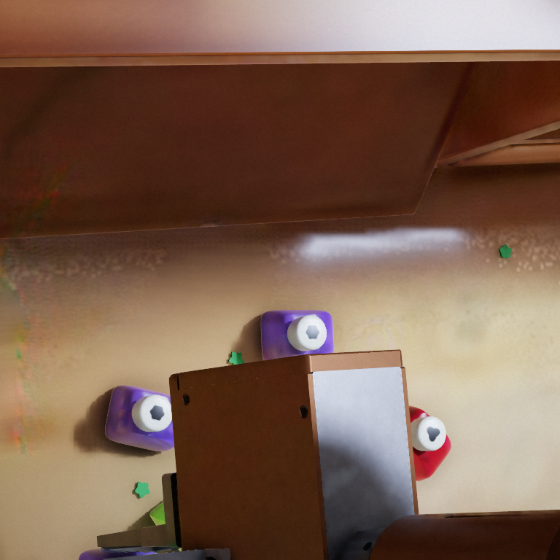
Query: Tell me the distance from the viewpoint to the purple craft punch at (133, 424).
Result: Close to 79.6 centimetres.
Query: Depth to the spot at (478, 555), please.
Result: Close to 56.8 centimetres.
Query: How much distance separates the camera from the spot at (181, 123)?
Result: Roughly 79.2 centimetres.
